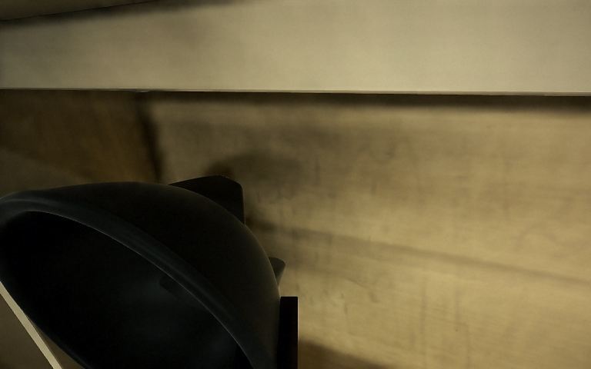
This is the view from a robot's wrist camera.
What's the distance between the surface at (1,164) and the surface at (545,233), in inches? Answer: 9.9 inches
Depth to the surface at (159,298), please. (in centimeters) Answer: 13.6 centimeters
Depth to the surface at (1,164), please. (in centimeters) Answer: 10.0 centimeters
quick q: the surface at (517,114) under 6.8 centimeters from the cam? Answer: Nope
